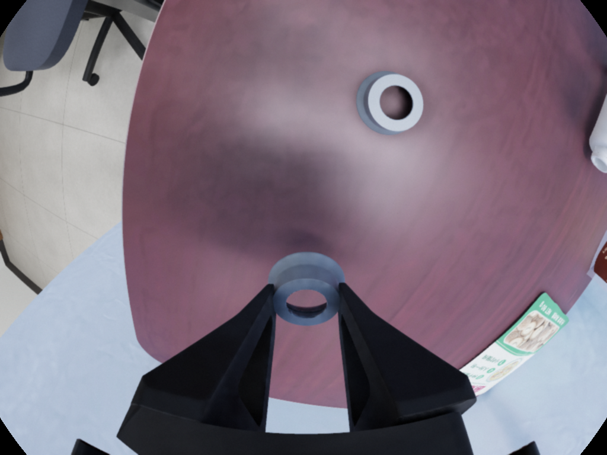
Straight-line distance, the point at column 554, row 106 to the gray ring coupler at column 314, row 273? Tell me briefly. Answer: About 0.228 m apart.
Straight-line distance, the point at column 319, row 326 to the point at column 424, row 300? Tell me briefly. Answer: About 0.095 m apart.
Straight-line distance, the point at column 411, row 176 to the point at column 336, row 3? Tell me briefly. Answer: About 0.115 m apart.
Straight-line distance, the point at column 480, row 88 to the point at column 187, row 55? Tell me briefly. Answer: About 0.183 m apart.
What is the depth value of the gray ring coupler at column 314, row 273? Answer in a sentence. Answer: Its depth is about 0.104 m.
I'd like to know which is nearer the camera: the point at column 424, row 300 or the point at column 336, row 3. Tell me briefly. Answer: Closer: the point at column 336, row 3
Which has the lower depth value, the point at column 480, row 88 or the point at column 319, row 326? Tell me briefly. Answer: Looks like the point at column 480, row 88.
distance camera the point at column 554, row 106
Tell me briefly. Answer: Roughly 0.105 m.
